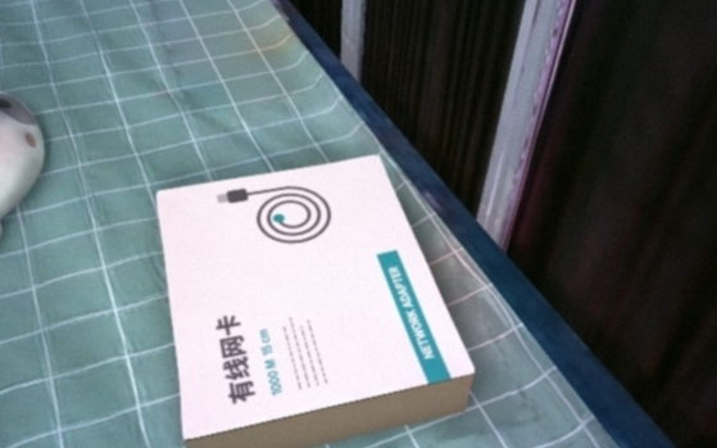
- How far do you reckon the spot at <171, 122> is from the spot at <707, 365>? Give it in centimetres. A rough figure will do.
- 56 centimetres
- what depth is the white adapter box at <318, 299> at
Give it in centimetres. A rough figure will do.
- 47 centimetres
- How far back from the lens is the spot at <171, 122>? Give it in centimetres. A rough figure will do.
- 65 centimetres
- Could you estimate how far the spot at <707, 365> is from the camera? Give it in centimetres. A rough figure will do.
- 73 centimetres
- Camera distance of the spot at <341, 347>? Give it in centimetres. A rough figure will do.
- 44 centimetres
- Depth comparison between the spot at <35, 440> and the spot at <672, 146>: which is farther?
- the spot at <672, 146>
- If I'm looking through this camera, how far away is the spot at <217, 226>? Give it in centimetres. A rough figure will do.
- 51 centimetres
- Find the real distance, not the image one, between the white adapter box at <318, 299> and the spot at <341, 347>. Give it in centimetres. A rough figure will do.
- 4 centimetres
